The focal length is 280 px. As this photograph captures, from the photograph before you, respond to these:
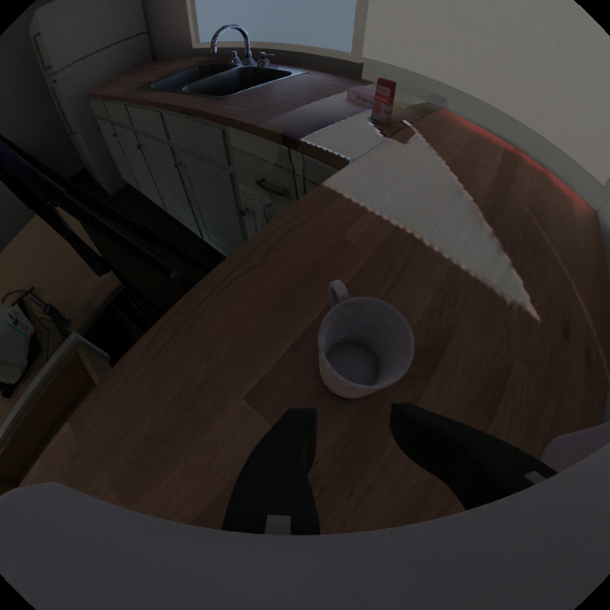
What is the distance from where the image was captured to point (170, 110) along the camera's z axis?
71.2 centimetres

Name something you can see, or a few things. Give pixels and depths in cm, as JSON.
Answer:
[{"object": "drawer", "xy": [264, 181], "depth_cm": 72.8}, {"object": "white mug", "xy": [359, 337], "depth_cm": 29.9}, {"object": "pale pink box", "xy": [353, 94], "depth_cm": 63.9}]

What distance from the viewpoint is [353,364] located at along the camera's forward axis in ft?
0.975

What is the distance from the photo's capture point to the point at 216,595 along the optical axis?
0.023 meters

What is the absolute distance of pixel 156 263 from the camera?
1.444ft

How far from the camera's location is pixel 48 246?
0.554 meters

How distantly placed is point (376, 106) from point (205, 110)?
0.477m

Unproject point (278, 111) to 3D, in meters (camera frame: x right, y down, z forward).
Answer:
(-0.070, -0.507, 0.612)

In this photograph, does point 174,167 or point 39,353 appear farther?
point 174,167

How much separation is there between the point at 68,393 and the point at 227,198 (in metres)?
0.780

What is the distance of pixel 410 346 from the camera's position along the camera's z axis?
22.4 cm

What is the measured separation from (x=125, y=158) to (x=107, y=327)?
112.9cm

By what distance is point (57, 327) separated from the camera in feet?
1.274

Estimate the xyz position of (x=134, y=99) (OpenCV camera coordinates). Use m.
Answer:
(-0.706, -0.851, 0.788)

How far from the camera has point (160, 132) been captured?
2.838ft

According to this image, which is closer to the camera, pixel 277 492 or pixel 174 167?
pixel 277 492

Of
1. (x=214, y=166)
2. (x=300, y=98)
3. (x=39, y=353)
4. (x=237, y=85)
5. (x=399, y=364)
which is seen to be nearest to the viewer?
(x=399, y=364)

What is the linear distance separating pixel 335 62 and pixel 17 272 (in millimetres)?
1344
